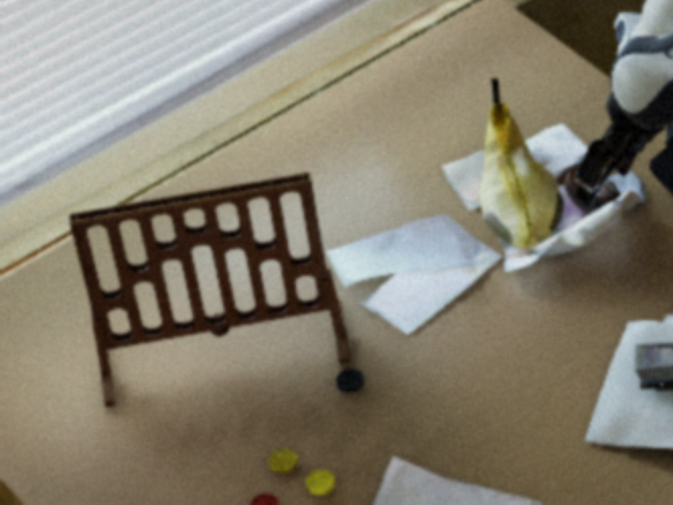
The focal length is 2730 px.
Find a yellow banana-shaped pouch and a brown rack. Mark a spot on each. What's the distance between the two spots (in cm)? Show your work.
Yellow banana-shaped pouch: pixel (517, 220), depth ≈ 314.2 cm
Brown rack: pixel (317, 270), depth ≈ 301.5 cm
Gap across the image ≈ 22.8 cm
Depth gap = 314.2 − 301.5 = 12.7 cm
Total distance = √(gap across the image² + depth gap²) = √(22.8² + 12.7²) = 26.1 cm
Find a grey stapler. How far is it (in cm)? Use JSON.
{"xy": [667, 362], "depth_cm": 292.8}
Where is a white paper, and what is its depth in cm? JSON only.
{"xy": [422, 254], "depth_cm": 315.4}
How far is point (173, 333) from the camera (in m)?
3.041
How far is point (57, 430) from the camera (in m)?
3.020
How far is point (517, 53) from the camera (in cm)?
342.9
